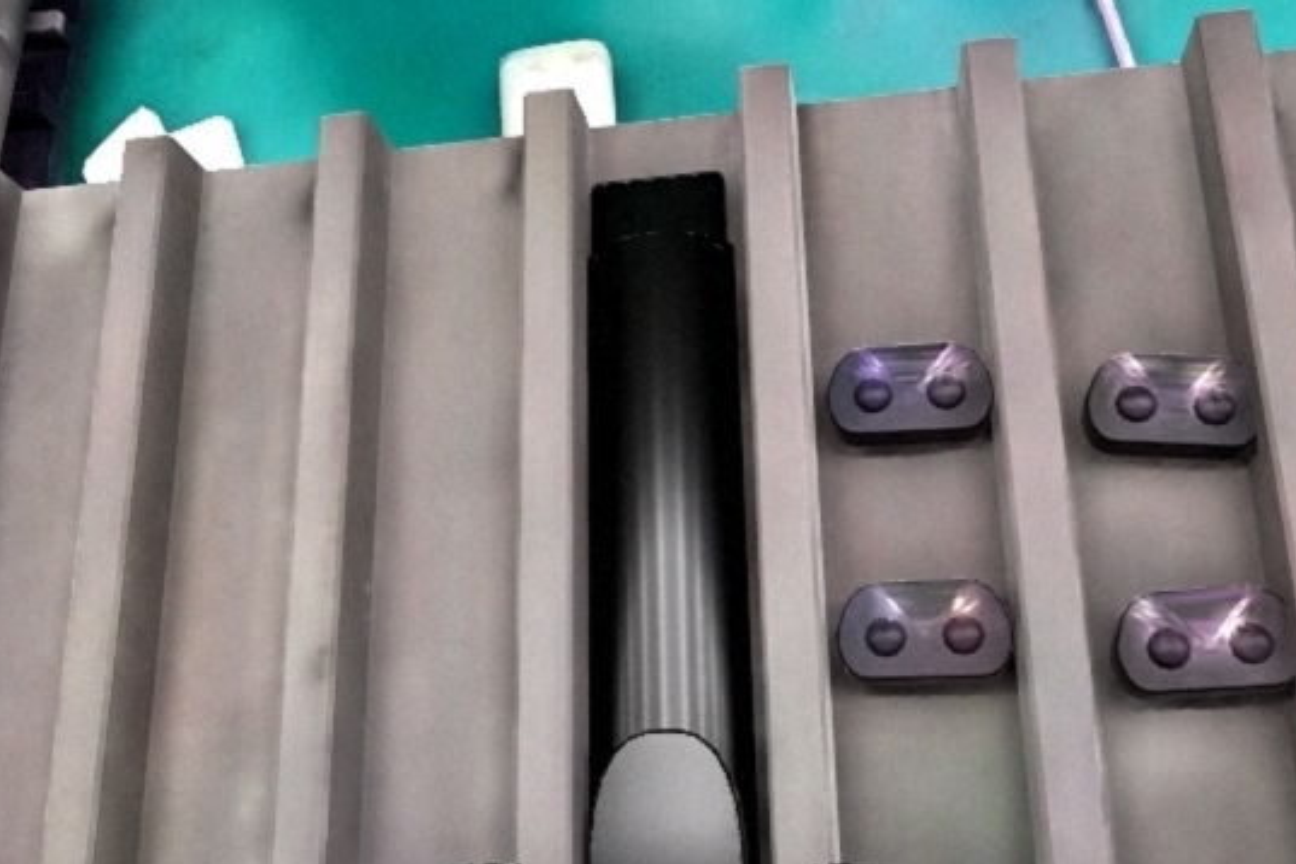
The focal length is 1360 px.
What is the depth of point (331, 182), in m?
0.205
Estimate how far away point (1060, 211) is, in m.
0.197
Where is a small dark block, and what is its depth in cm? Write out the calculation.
Pixel: (894, 384)
Edge pixels: (907, 345), (911, 443)
Size in the image = √((911 − 907)² + (443 − 345)²) = 98 px
Actual size ≈ 1.4 cm
Distance from the camera = focal length × actual size / size in the image = 1360 × 1.4 / 98 = 19.4 cm
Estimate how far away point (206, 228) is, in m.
0.220
